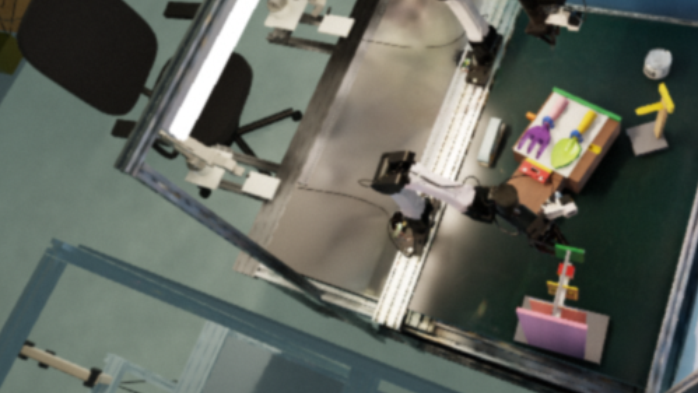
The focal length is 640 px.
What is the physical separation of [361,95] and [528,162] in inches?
26.20

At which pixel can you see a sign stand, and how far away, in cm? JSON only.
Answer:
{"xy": [652, 137], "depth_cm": 182.1}

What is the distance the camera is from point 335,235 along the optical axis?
204.8 centimetres

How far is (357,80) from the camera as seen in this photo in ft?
7.404

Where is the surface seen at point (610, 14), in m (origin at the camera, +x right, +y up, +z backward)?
(0.864, 0.601, -2.063)

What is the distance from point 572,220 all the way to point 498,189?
44.4 centimetres

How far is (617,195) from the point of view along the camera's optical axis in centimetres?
180.8

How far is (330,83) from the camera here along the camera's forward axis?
2.299m

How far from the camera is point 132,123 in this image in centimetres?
260.4

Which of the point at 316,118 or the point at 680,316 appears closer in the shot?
the point at 680,316

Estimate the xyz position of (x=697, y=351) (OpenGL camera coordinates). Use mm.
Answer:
(759, -339, -1343)

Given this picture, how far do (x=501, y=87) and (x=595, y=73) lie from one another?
29.4cm

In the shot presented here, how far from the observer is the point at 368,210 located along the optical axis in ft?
6.708

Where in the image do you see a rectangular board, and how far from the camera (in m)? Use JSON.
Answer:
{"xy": [563, 118], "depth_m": 1.859}

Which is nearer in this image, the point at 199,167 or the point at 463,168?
the point at 463,168

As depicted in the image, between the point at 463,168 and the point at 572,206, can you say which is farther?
the point at 463,168

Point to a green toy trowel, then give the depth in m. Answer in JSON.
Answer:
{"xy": [567, 154], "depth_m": 1.810}

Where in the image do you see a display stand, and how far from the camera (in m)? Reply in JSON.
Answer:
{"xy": [549, 326], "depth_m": 1.402}

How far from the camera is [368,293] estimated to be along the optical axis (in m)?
1.936

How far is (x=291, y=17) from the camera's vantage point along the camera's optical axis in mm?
2389

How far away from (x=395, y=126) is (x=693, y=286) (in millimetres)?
1023
